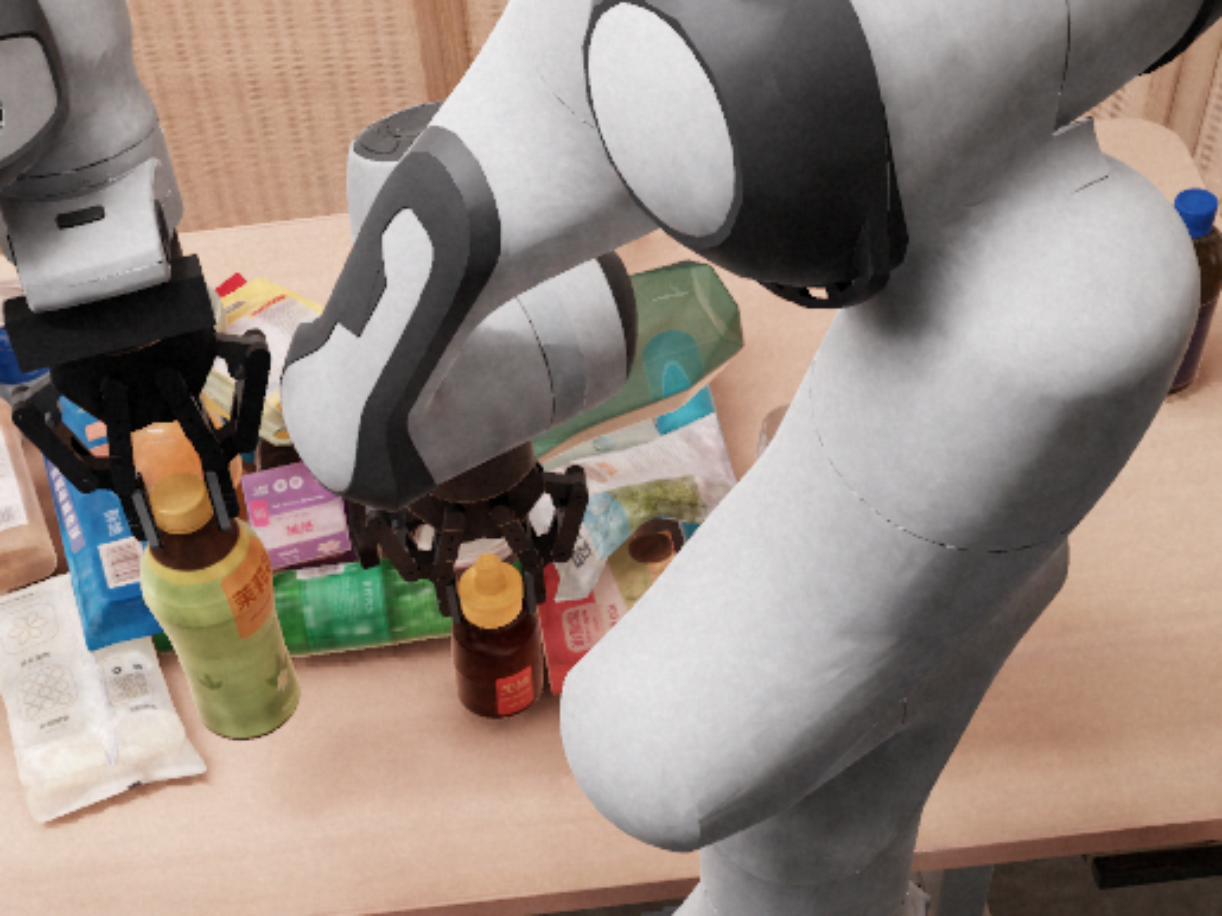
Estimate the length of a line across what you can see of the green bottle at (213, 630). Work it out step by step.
Actual size ≈ 6.1 cm
Edges: (171, 641), (277, 616)
Size in pixels = √((277 − 171)² + (641 − 616)²) = 109 px
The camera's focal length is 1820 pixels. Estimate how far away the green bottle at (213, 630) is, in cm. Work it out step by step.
Depth = focal length × actual size ÷ size in pixels = 1820 × 6.1 ÷ 109 = 101.9 cm
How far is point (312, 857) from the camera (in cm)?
116.7
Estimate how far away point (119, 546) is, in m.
1.23
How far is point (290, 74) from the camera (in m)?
2.31
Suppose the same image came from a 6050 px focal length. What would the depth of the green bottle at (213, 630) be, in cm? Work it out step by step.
Depth = focal length × actual size ÷ size in pixels = 6050 × 6.1 ÷ 109 = 338.6 cm
